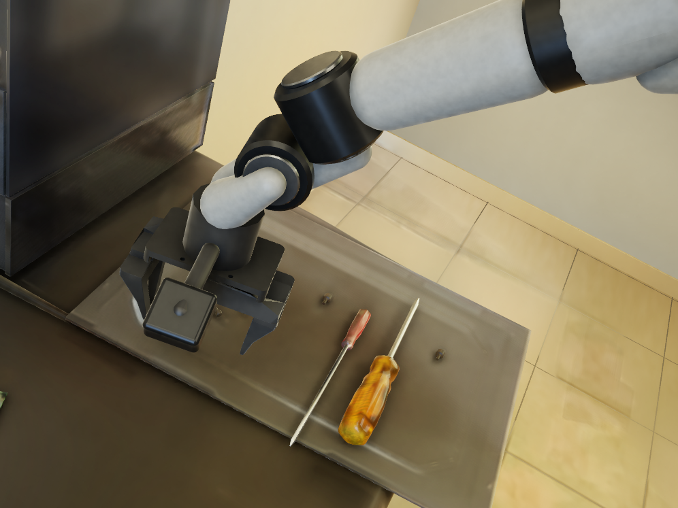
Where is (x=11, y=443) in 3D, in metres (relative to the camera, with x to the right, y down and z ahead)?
(-0.259, 0.150, 0.601)

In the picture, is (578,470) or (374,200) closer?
(578,470)

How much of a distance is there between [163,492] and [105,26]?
405 mm

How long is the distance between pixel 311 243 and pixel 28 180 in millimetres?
336

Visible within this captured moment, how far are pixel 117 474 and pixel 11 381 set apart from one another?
0.13 m

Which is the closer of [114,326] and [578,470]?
[114,326]

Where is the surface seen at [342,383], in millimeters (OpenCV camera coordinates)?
(3, 127, 746)

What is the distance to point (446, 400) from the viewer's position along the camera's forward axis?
2.536 feet

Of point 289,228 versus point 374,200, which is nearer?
point 289,228

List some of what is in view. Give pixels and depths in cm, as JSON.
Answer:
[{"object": "red handled screwdriver", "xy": [361, 324], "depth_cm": 80.0}, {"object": "orange handled screwdriver", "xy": [357, 417], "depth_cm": 68.0}]

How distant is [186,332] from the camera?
53.3cm

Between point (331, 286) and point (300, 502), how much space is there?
275 millimetres

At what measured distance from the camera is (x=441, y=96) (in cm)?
46.3

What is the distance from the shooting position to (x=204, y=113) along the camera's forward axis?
93.9 cm

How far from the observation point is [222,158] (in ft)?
5.66

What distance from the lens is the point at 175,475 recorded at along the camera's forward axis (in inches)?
24.52

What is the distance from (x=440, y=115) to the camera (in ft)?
1.57

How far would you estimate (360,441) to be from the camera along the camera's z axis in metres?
0.68
